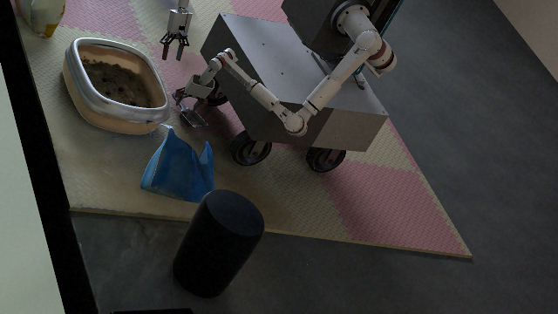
the black canister near x=229, y=221 camera distance	3.77 meters.
camera range to the grey litter scoop near x=188, y=113	4.70 meters.
nearer the camera, the spot at pixel x=34, y=22 or the spot at pixel x=92, y=297	The spot at pixel x=92, y=297.
closer to viewer the blue plastic bag near x=176, y=166 vs the spot at pixel x=550, y=308	The blue plastic bag near x=176, y=166.
the spot at pixel x=300, y=286 range from camera	4.21 meters.
depth at the spot at pixel x=251, y=83	4.16 meters.
point-to-point distance the black canister near x=229, y=221–the blue plastic bag near x=176, y=166	0.52 meters.
depth of the spot at pixel x=451, y=203	5.19 meters.
